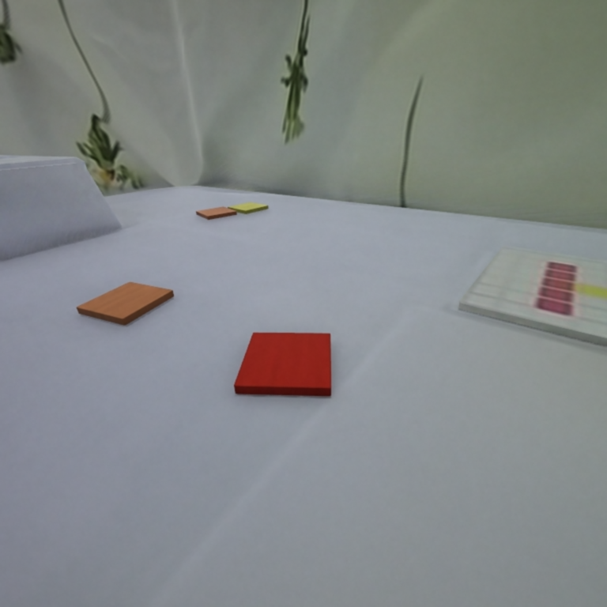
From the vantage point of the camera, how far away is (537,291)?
130 millimetres

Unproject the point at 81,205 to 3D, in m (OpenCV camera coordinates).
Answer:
(-0.148, -0.065, 0.219)

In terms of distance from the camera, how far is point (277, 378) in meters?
0.088

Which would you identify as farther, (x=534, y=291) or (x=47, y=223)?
(x=47, y=223)

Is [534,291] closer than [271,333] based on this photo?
No

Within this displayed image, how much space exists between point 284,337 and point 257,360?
0.55 inches

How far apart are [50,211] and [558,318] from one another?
27.0 cm

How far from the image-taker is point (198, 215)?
27.6 cm

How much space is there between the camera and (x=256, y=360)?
0.096 m

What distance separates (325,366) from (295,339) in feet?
0.053

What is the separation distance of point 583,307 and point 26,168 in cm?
28.3

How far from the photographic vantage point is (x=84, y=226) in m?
0.223

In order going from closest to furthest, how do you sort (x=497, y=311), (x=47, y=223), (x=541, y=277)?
(x=497, y=311), (x=541, y=277), (x=47, y=223)

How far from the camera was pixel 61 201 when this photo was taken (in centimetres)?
20.8

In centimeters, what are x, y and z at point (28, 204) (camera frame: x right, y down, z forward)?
(-16.3, -5.9, 19.4)

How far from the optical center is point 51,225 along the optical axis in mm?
207

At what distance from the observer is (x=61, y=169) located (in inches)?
8.02
